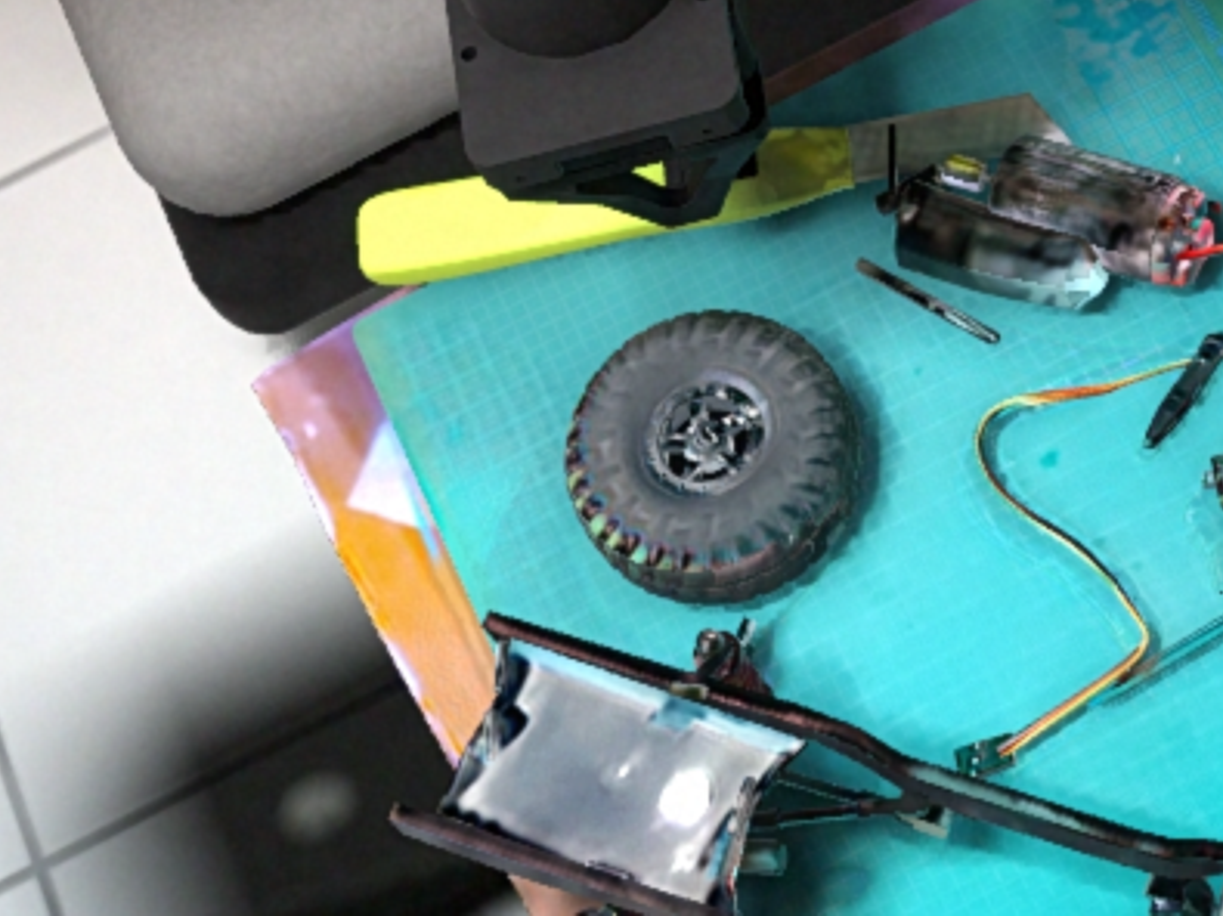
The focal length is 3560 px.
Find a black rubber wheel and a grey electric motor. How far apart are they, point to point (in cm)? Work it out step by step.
Black rubber wheel: pixel (716, 502), depth: about 90.2 cm
Grey electric motor: pixel (1029, 230), depth: about 92.3 cm
Gap in the image plane: about 10.6 cm
Depth gap = 92.3 - 90.2 = 2.1 cm
Total distance = sqrt(gap in the image plane^2 + depth gap^2) = sqrt(10.6^2 + 2.1^2) = 10.8 cm
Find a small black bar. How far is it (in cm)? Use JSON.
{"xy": [1159, 428], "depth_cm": 91.5}
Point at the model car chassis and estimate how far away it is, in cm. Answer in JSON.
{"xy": [630, 806], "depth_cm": 83.7}
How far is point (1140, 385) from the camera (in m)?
0.93
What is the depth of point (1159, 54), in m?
0.97
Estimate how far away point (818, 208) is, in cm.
96.7
